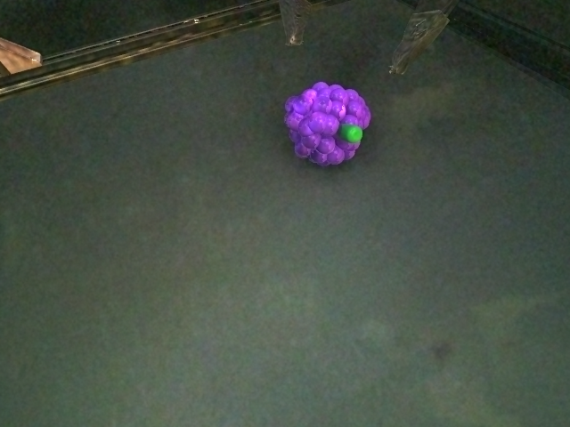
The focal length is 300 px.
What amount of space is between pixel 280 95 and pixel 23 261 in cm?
21.2

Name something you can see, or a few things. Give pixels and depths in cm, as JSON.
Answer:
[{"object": "purple grapes", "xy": [313, 116], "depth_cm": 16.1}]

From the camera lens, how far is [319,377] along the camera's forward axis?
0.427ft

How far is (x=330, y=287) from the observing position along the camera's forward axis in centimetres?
15.3

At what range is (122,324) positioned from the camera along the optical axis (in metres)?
0.150

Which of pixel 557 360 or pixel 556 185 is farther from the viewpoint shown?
pixel 556 185

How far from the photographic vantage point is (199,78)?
0.903 ft

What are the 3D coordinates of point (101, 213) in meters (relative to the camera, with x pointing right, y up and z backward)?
(-0.118, 0.000, -0.191)

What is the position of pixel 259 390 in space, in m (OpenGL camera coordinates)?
(-0.011, -0.077, -0.129)

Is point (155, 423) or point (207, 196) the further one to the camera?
point (207, 196)

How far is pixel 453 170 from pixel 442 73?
0.114 metres

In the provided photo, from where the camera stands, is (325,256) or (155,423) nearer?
(155,423)

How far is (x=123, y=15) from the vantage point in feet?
0.980

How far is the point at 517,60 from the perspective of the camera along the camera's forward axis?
10.11 inches

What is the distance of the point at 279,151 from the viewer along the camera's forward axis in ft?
0.698

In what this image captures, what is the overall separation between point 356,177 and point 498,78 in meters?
0.164

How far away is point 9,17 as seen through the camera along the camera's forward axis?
0.864ft

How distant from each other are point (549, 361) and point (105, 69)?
397 mm
